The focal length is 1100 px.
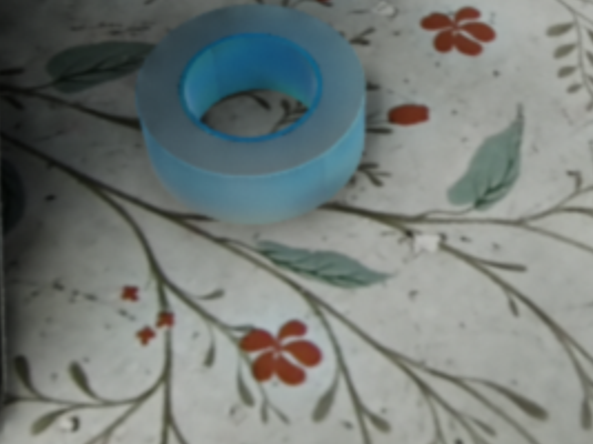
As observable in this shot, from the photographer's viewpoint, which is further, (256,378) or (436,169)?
(436,169)

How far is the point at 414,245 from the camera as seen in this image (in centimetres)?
23.2

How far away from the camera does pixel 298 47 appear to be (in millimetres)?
240

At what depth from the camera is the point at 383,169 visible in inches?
9.58

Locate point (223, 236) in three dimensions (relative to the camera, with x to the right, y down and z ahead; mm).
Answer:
(-15, 3, 235)

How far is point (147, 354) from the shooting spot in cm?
22.0

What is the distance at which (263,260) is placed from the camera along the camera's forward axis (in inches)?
9.09

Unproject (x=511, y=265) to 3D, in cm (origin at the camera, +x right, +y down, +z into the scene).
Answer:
(4.5, 0.9, 22.8)

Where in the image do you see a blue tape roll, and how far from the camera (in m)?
(265, 165), 0.222 m

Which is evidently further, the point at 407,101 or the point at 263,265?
the point at 407,101

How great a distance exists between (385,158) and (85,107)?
0.229 feet

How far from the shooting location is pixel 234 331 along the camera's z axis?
0.222 meters

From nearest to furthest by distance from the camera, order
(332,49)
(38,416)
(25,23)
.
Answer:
(38,416)
(332,49)
(25,23)

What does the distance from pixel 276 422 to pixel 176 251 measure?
0.045m

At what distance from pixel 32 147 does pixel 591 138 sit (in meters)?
0.126

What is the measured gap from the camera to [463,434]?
0.207m

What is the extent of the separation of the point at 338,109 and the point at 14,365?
8.3 centimetres

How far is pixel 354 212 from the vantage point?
237 millimetres
